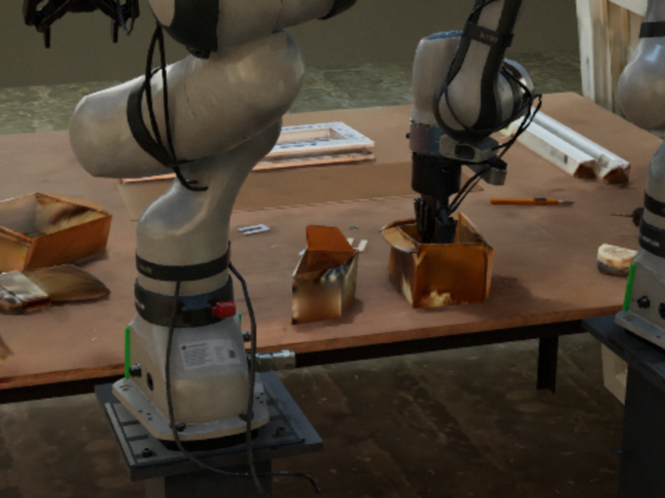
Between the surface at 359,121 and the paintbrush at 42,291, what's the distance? Roughly 1.17 meters in a straight line.
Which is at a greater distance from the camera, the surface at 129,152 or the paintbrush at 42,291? The paintbrush at 42,291 is further.
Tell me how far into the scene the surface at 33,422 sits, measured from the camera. 3.40 meters, roughly.
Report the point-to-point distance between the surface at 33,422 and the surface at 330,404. It's about 0.72 meters.
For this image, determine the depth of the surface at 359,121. It's about 3.12 meters away.
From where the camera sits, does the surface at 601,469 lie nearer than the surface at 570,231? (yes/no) no
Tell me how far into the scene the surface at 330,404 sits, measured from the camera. Estimated at 3.51 meters.
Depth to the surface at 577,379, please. Close to 3.66 meters.
